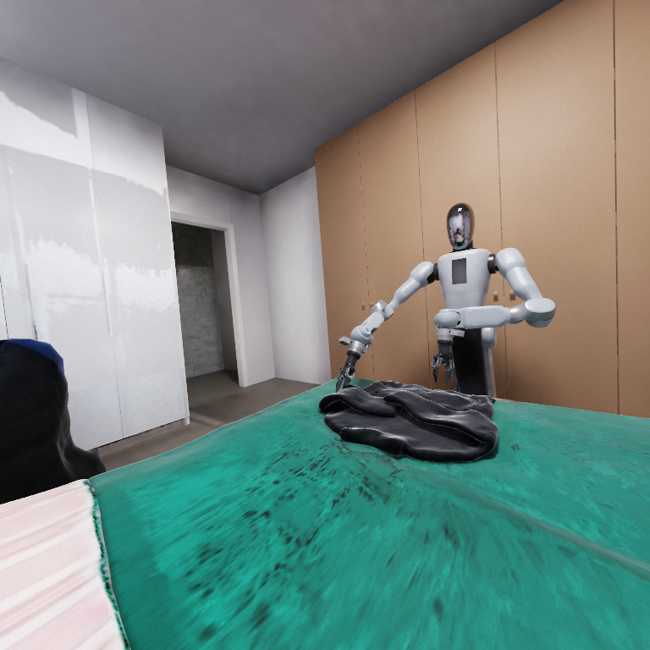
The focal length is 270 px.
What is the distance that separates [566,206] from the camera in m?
1.503

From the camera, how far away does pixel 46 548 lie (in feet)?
1.730

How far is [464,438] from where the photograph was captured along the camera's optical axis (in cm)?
79.4

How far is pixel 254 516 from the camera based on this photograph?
0.578 m

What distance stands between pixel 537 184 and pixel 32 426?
2.840 metres

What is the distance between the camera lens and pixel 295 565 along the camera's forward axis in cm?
46.1

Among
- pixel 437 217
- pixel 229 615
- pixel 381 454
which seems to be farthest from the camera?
pixel 437 217

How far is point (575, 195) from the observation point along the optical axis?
58.18 inches

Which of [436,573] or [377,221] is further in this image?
[377,221]

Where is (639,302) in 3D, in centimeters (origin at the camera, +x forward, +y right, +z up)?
(136.6, 161.2, 11.5)

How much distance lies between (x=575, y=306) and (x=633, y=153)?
78.5 cm

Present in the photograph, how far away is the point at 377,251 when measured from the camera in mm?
2264

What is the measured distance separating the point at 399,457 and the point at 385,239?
183.5 cm

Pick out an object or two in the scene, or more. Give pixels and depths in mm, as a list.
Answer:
- black jacket (408, 414): 993 mm

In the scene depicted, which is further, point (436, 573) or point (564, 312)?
point (564, 312)

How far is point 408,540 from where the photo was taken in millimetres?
485

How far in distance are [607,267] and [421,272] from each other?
3.152ft

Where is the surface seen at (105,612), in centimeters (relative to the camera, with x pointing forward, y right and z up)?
(40.2, -33.1, -43.3)
